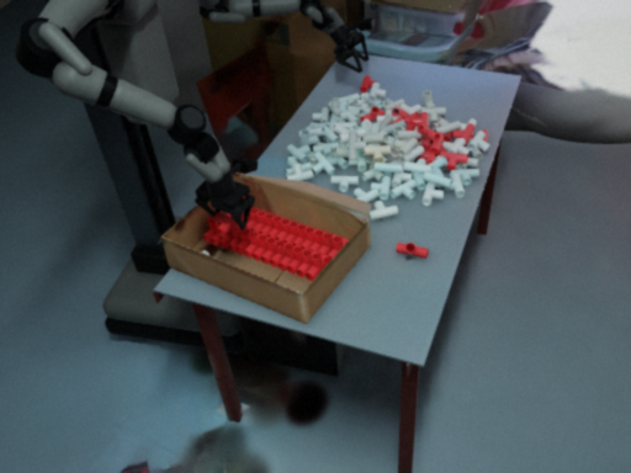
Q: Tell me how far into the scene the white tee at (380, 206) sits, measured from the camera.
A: 5.1 feet
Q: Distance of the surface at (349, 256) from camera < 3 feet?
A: no
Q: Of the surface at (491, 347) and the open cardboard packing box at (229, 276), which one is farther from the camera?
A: the surface at (491, 347)
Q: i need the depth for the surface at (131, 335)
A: 6.7 feet
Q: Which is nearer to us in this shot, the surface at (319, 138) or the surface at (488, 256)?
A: the surface at (319, 138)
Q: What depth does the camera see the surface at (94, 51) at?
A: 5.1 feet
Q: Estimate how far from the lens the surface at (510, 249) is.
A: 7.5 feet
